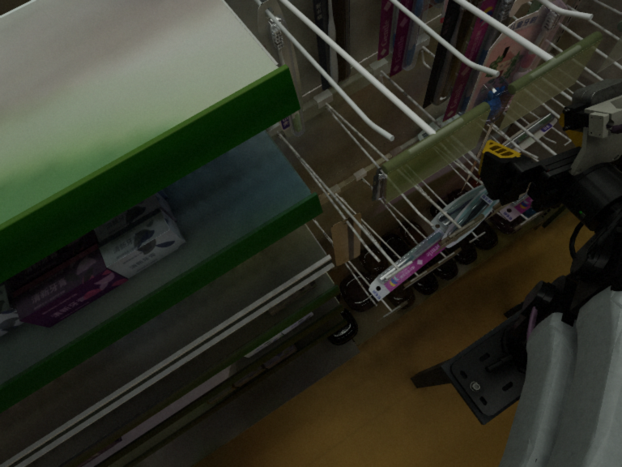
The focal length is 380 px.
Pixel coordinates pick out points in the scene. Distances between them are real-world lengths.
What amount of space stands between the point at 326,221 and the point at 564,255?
110.0 cm

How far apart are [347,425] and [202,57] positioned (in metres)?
1.431

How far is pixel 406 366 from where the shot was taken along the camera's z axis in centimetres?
147.9

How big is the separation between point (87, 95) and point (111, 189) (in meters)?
0.088

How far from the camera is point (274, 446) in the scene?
142.7cm

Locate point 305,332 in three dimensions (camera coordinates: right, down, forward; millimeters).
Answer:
(-14, 271, 1031)

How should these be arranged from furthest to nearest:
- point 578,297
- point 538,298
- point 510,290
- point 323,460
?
point 510,290 > point 323,460 > point 538,298 > point 578,297

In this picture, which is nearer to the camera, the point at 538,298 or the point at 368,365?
the point at 538,298

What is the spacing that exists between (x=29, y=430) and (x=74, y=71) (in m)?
0.615

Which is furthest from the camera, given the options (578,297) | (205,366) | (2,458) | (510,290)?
(510,290)

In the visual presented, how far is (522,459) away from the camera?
0.882 ft

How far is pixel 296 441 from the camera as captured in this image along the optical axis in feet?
4.672

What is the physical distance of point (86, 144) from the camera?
284mm

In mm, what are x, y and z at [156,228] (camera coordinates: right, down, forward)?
(-175, -6, 427)

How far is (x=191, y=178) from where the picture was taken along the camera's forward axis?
0.503 m

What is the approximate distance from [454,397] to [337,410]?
1.456 ft

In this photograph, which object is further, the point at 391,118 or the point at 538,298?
the point at 391,118

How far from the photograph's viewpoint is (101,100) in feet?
0.988

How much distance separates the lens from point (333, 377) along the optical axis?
149.7cm

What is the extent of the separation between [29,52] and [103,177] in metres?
0.171

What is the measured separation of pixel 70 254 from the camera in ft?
1.408

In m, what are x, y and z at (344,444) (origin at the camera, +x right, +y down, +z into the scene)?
(0.125, 0.782, 1.400)
